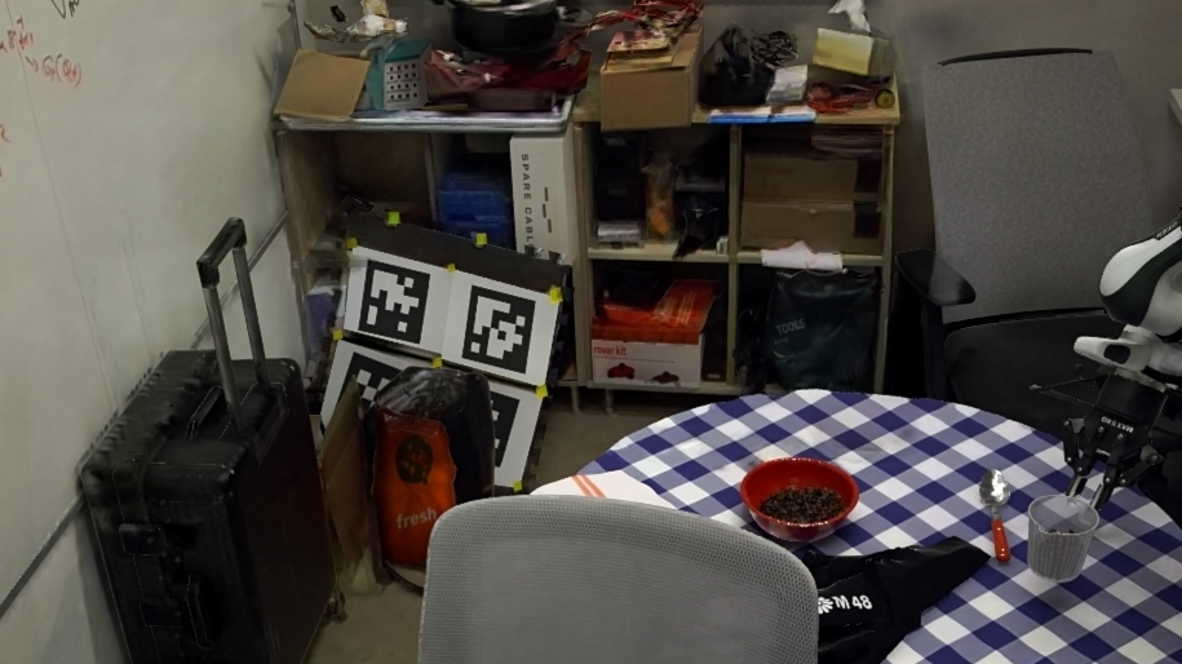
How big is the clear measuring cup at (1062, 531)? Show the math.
Actual size ≈ 11.0 cm
Opposite edges: (1061, 582), (1064, 496)
Size in the image = √((1064 − 1061)² + (582 − 496)²) = 86 px
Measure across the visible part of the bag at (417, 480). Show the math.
Actual size ≈ 27.1 cm
Opposite edges: (369, 483), (494, 476)
Size in the image = √((494 − 369)² + (483 − 476)²) = 125 px
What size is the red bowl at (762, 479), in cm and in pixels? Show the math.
Actual size ≈ 16.0 cm
Opposite edges: (742, 499), (858, 499)
Size in the image = 858 − 742 = 116 px
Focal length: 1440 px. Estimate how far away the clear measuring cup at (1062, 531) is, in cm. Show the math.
Distance = focal length × actual size ÷ size in the image = 1440 × 11.0 ÷ 86 = 184.2 cm
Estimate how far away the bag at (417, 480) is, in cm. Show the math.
Distance = focal length × actual size ÷ size in the image = 1440 × 27.1 ÷ 125 = 312.2 cm
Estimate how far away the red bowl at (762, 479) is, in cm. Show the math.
Distance = focal length × actual size ÷ size in the image = 1440 × 16.0 ÷ 116 = 198.6 cm
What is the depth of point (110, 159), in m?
2.564
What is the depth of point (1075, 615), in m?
1.868
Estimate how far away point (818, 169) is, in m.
3.245
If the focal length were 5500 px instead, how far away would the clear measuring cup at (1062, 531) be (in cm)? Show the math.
Distance = focal length × actual size ÷ size in the image = 5500 × 11.0 ÷ 86 = 703.5 cm
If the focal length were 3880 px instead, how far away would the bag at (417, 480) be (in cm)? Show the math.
Distance = focal length × actual size ÷ size in the image = 3880 × 27.1 ÷ 125 = 841.2 cm
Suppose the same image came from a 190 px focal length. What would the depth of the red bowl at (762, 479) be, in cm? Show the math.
Distance = focal length × actual size ÷ size in the image = 190 × 16.0 ÷ 116 = 26.2 cm
